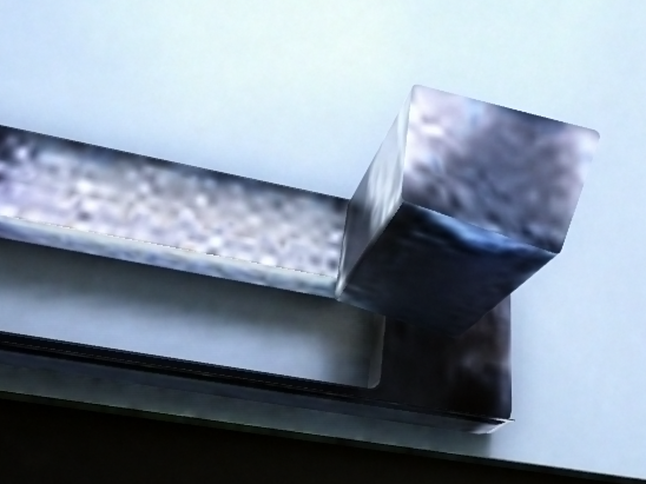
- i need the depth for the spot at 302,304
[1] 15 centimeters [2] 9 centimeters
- 1
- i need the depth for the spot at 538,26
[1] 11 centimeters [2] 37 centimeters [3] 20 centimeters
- 3
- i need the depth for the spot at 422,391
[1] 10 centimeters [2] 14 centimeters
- 2
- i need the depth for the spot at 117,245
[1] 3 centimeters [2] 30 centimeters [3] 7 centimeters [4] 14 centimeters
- 4
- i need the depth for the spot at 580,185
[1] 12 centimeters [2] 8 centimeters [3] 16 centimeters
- 1
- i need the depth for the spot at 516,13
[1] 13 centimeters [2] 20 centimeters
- 2
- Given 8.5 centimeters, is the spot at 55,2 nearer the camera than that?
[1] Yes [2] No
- 2
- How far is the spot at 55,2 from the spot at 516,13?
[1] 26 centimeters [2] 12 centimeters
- 2
